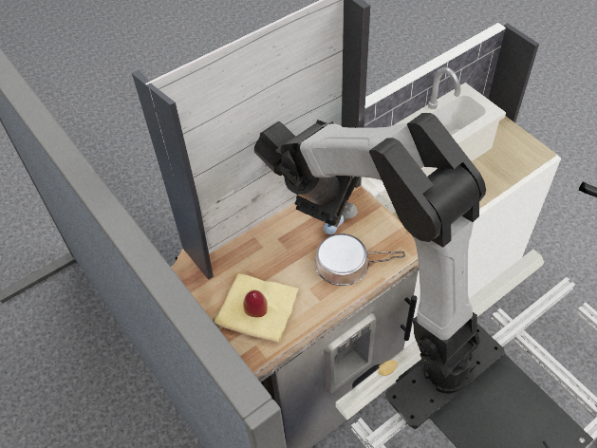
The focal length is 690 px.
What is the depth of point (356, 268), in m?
1.186
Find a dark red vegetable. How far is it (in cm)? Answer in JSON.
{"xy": [251, 305], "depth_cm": 113.0}
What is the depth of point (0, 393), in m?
1.717
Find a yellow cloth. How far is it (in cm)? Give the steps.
Pixel: (234, 298)
Opposite edges: (226, 298), (289, 316)
Apparent span = √((289 − 226)² + (316 − 298)²) = 66 px
Physical span ≈ 11.4 cm
Distance from the camera = focal length × physical span ÷ apparent span = 690 × 11.4 ÷ 66 = 119.2 cm
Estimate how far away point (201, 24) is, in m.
2.607
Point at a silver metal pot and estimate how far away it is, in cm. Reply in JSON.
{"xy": [338, 254], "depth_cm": 120.3}
